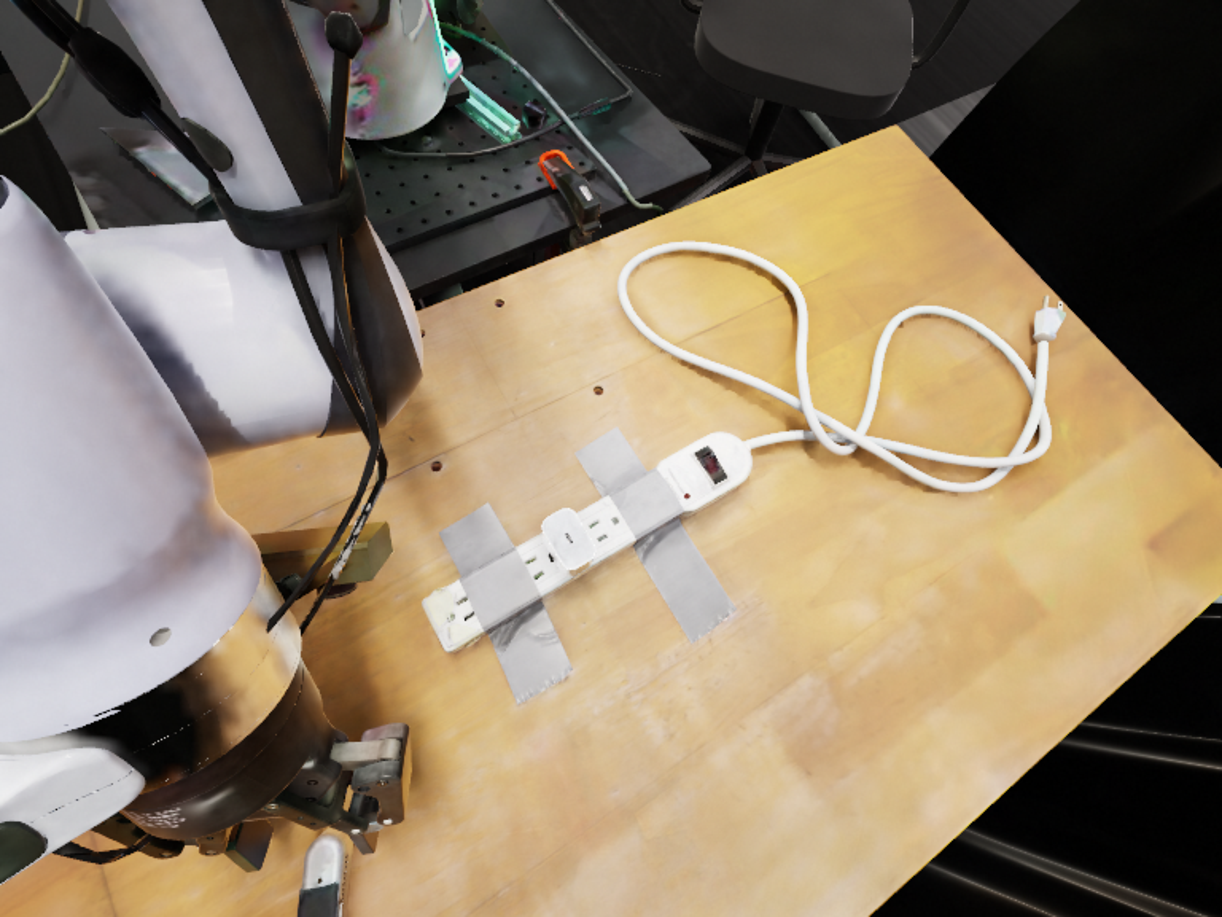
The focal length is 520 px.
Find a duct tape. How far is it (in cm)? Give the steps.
Location: (548, 663)
Endpoints: (466, 516), (547, 688)
Size in the image = √((547 − 466)² + (688 − 516)²) = 190 px
Actual size ≈ 14.9 cm
Distance from the camera = focal length × actual size / size in the image = 520 × 14.9 / 190 = 40.8 cm
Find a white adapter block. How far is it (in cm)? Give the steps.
Location: (568, 530)
Endpoints: (552, 514), (584, 569)
Size in the image = √((584 − 552)² + (569 − 514)²) = 64 px
Actual size ≈ 4.7 cm
Distance from the camera = focal length × actual size / size in the image = 520 × 4.7 / 64 = 38.2 cm
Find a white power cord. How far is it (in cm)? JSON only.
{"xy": [856, 438], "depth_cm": 45.7}
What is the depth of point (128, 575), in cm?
13.9
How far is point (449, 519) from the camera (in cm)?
42.6
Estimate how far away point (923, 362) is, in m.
0.530
